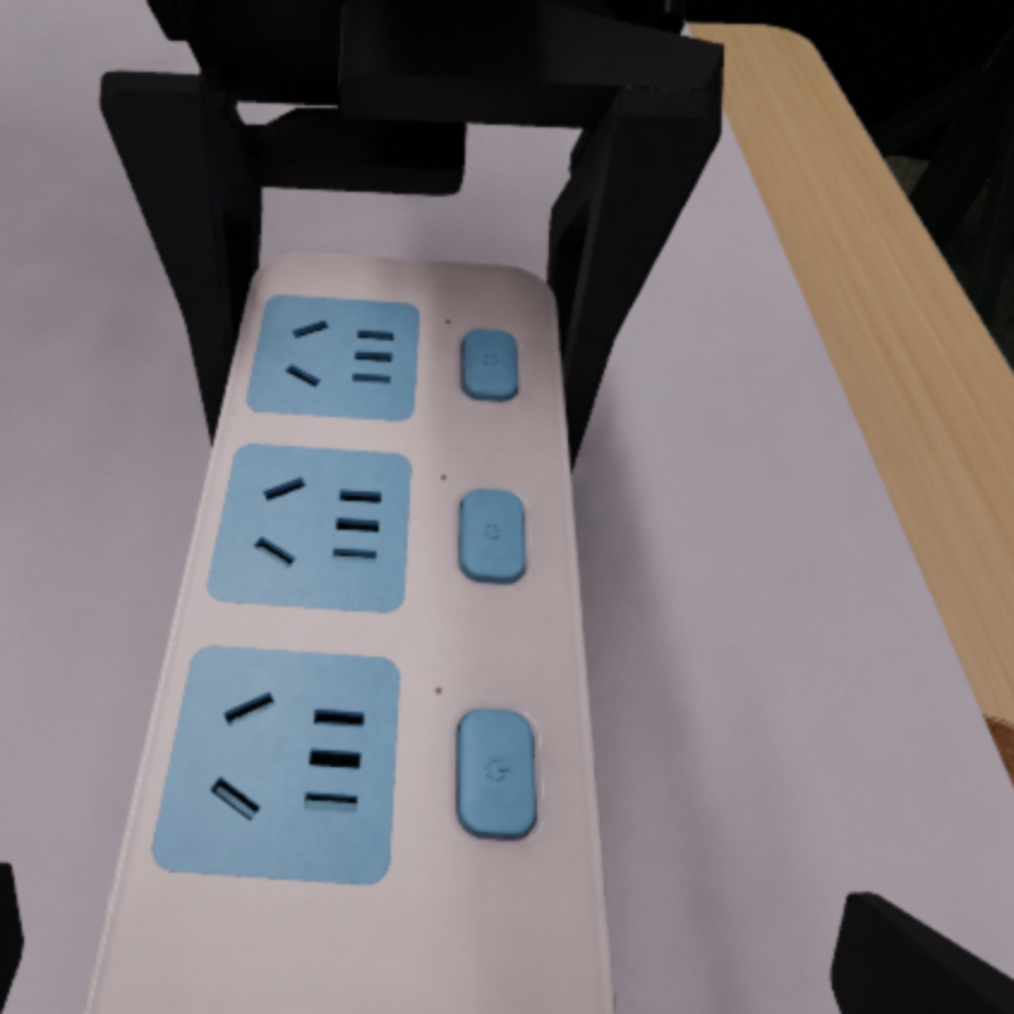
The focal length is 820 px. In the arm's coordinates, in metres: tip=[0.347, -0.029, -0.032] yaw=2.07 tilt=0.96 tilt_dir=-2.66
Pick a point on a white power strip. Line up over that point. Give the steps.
White power strip: pixel (320, 842)
Where the gripper would land: (416, 937)
Gap right in the image ≈ -0.014 m
Gap up in the image ≈ 0.012 m
Image right, in the arm's axes = (cos(yaw), sin(yaw)) = (cos(2.07), sin(2.07)) = (-0.479, 0.878)
Image up, in the arm's axes = (-sin(yaw), cos(yaw)) = (-0.878, -0.479)
Move = gap right * image right + gap up * image up = -0.014 * (-0.479, 0.878) + 0.012 * (-0.878, -0.479) = (-0.004, -0.018) m
Target = tip + move = (0.347, -0.029) + (-0.004, -0.018) = (0.343, -0.047) m
Length of the move = sqrt((-0.004)^2 + (-0.018)^2) = 0.018 m
Lined up to begin with (within 0.02 m)? 0.018 < 0.02, so yes
